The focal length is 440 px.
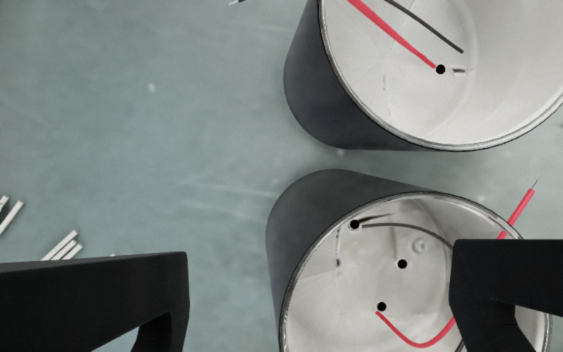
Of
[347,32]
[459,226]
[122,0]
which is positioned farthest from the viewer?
[122,0]

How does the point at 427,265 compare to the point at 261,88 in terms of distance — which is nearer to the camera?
the point at 427,265

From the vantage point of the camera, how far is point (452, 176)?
30.9 cm

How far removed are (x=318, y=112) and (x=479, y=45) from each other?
3.50 inches

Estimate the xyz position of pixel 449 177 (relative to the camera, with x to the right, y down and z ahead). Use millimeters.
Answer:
(117, 1, 309)

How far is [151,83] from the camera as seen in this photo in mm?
291

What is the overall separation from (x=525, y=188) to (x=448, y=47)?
0.140 m

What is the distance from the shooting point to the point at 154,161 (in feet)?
0.966

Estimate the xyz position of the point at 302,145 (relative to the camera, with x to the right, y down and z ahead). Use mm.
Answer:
(14, -21, 300)

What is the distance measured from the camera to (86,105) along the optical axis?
28.9 cm

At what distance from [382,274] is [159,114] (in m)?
0.174

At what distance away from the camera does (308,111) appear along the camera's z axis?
0.764ft

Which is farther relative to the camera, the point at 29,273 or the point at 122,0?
the point at 122,0

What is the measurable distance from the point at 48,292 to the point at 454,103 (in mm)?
229

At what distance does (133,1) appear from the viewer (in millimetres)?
287

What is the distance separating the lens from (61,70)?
0.287m

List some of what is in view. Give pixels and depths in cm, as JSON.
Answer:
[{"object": "white stick", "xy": [4, 223], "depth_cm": 28.7}]

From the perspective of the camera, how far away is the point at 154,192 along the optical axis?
296mm
